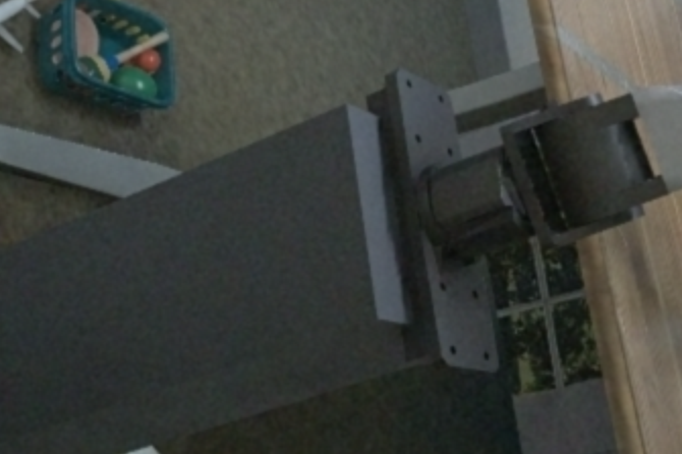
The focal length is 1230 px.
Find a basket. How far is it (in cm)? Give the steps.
Location: (151, 27)
Edges: (38, 29), (174, 75)
Span in pixels = sqrt((174 - 38)**2 + (75 - 29)**2) = 144 px
Actual span ~ 21.3 cm
Distance from the camera = focal length * actual span / span in pixels = 1230 * 21.3 / 144 = 181.9 cm
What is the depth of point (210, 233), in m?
0.814
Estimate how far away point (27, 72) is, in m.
1.751
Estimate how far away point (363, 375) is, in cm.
86.7
